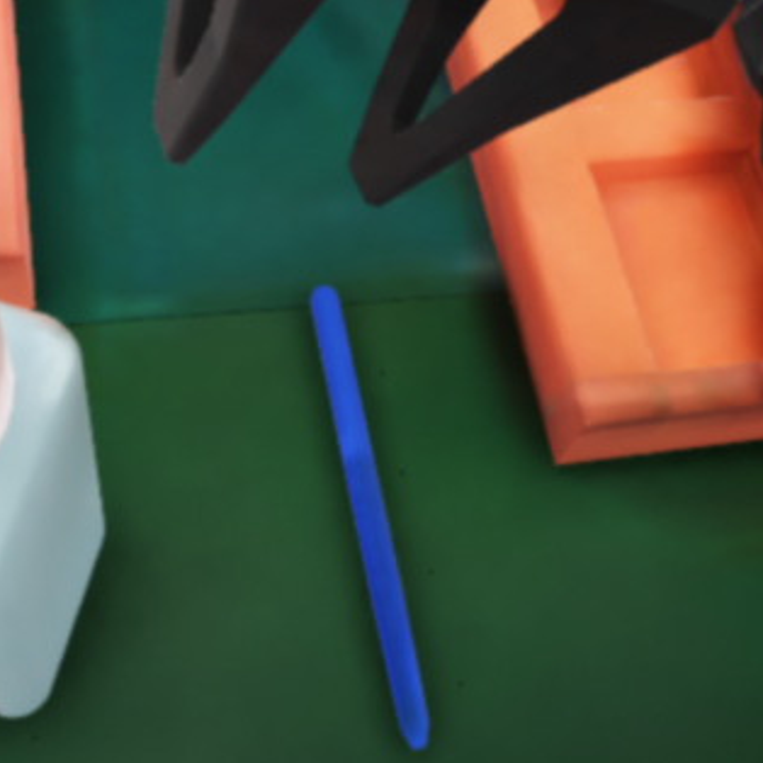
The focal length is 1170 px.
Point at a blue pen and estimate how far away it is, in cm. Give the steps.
Pixel: (353, 455)
Edge pixels: (323, 287), (418, 748)
Size in pixels = sqrt((418 - 323)^2 + (748 - 287)^2) = 471 px
Real size: about 12.1 cm
Depth = focal length * real size / size in pixels = 1170 * 12.1 / 471 = 30.1 cm
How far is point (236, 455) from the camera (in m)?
0.306
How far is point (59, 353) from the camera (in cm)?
20.3
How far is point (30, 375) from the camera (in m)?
0.198
